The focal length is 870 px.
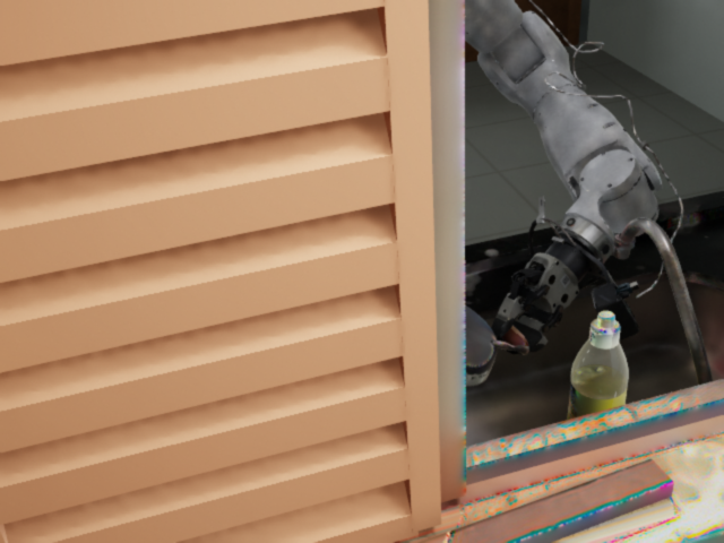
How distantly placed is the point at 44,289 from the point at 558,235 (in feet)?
2.468

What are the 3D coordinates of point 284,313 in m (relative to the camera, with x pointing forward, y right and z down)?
(0.549, -0.049, 0.027)

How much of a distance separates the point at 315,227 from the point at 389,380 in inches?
5.21

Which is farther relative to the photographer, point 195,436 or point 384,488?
point 384,488

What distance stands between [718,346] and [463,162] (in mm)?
889

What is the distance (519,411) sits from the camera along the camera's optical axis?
1.242 m

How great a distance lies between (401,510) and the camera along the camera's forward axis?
0.665m

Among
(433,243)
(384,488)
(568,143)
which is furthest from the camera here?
(568,143)

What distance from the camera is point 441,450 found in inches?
26.32

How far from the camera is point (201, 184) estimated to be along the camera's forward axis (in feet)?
1.570

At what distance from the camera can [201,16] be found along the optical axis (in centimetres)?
43.0

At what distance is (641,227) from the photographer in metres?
0.905

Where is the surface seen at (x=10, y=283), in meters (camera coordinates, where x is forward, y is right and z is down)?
(0.487, -0.196, 0.007)

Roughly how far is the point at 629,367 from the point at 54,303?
99.7 centimetres

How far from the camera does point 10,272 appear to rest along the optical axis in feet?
1.545

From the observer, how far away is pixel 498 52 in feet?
4.260

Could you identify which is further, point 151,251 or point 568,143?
point 568,143
